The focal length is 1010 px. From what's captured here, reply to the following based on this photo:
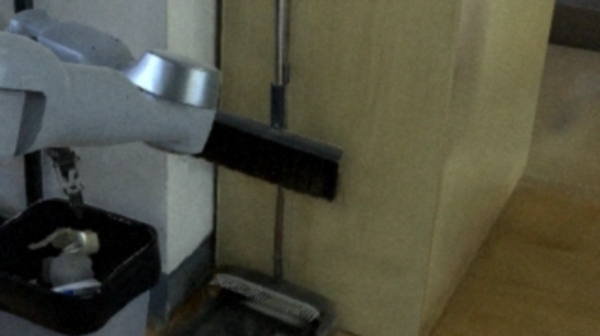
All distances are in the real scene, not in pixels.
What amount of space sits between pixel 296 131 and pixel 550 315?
0.62 m

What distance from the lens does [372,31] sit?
157.2cm

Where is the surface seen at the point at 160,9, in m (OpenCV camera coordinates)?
(-0.216, -0.246, 1.541)

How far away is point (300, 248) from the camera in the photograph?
1.82 meters

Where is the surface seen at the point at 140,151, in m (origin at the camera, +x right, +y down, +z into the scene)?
(-0.267, -0.028, 1.677)

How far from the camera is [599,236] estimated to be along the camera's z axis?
86.37 inches

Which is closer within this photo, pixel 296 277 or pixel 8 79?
pixel 8 79

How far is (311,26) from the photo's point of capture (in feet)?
5.29

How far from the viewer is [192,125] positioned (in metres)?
1.17

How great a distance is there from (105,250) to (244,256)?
279 millimetres

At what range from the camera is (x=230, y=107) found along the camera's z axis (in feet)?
5.75

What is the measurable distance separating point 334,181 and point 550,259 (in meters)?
0.66

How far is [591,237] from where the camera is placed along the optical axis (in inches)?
86.09

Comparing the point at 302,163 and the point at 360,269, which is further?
the point at 360,269

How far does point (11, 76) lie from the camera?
0.88 metres

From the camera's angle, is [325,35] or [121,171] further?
[121,171]

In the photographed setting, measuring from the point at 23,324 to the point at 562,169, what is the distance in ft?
4.58
